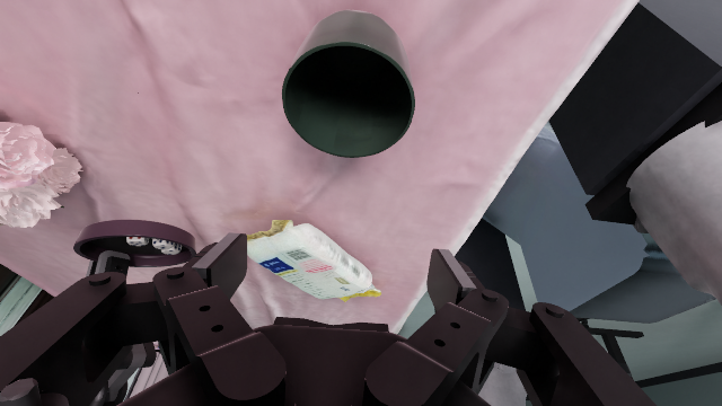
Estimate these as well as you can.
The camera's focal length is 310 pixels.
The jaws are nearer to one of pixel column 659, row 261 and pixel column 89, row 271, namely pixel column 89, row 271.
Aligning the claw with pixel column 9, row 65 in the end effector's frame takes 26.4 centimeters to the left and 10.4 centimeters up.
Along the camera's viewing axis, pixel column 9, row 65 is 24.7 centimeters out.
